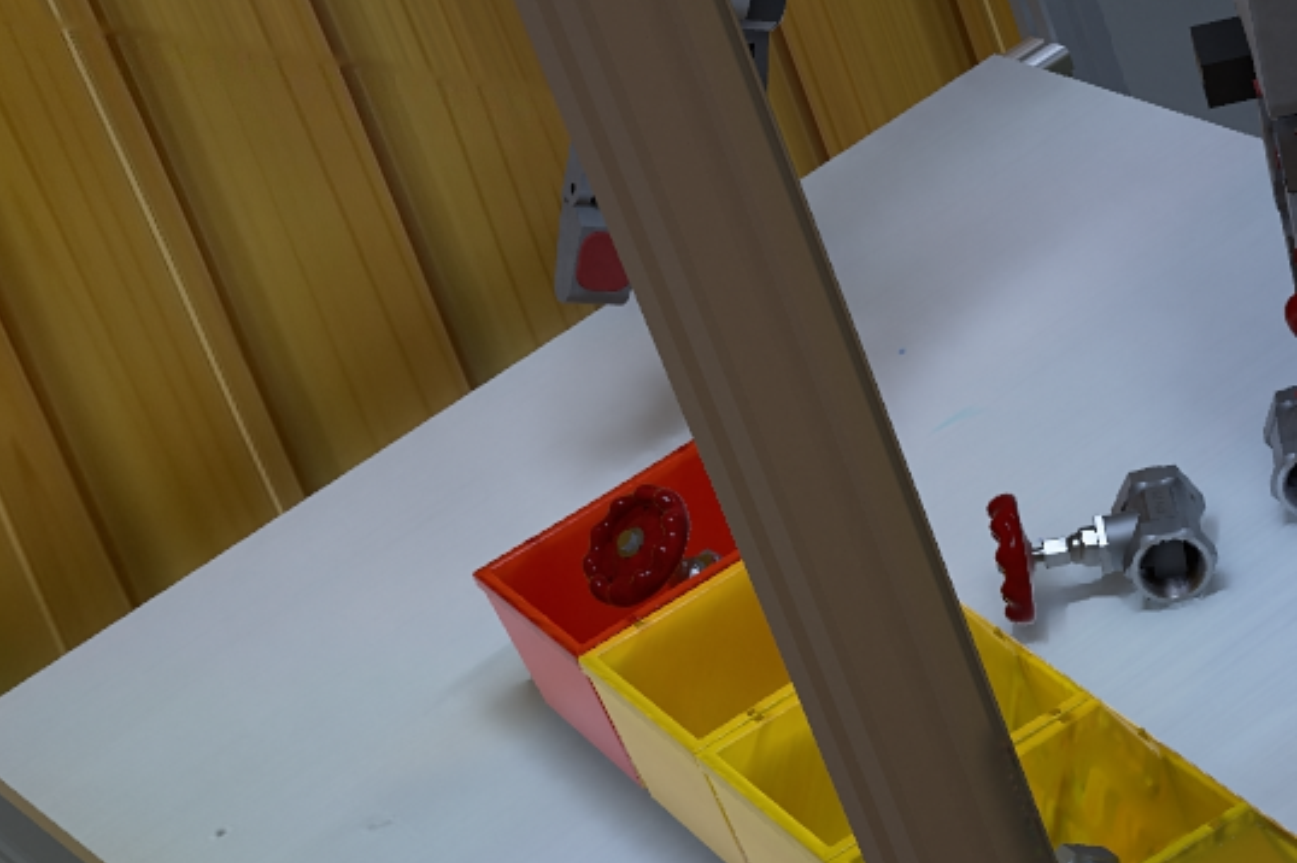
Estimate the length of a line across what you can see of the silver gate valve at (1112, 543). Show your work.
True size ≈ 9.5 cm
Endpoints: (996, 565), (1200, 527)
Apparent size = √((1200 - 996)² + (565 - 527)²) = 208 px
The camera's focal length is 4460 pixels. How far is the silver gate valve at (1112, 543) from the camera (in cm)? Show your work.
Depth = focal length · true size / apparent size = 4460 · 9.5 / 208 = 203.7 cm
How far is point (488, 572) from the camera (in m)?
2.151
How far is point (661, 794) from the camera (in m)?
2.067
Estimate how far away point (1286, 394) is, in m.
2.116
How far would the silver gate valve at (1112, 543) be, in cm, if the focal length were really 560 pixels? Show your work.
Depth = focal length · true size / apparent size = 560 · 9.5 / 208 = 25.6 cm
